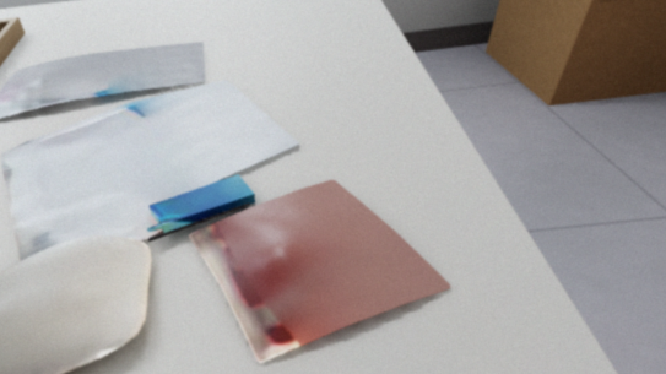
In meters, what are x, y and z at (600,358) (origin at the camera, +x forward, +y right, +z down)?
(0.217, 0.108, 0.074)

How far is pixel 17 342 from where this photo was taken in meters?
0.18

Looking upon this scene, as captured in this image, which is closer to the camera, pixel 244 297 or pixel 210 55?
pixel 244 297

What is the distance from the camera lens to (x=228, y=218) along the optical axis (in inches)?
10.73

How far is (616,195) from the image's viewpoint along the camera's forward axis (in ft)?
4.82

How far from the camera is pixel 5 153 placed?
325 mm

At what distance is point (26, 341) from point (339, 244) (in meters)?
0.17

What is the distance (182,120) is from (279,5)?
0.974 ft

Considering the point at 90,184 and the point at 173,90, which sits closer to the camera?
the point at 90,184

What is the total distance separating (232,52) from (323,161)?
22.7 cm

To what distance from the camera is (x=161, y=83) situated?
0.42 meters

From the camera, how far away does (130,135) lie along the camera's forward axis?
349 millimetres

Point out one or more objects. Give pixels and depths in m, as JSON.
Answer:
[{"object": "small blue block", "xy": [225, 190], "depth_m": 0.287}, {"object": "grey plastic bag", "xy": [144, 70], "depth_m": 0.444}, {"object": "white plastic bag", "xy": [66, 169], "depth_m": 0.311}, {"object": "flat red packet", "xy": [328, 264], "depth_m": 0.241}]

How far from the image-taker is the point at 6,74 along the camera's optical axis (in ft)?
1.50

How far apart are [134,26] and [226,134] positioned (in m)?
0.32

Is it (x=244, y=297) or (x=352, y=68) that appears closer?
(x=244, y=297)

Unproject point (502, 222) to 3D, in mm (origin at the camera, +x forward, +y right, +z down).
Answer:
(285, 89, 22)

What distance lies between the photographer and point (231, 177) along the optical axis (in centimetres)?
29.9
